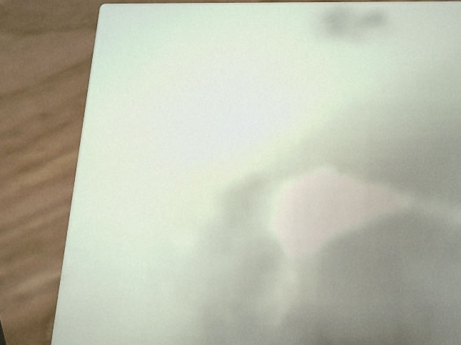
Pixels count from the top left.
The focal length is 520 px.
The surface at <414, 33> right of the gripper? Yes or no?
Yes
Operator question: is the surface at <98, 79> to the gripper's left in this view? Yes or no?
Yes
tool tip to the surface at <301, 16>, distance please
0.037 m
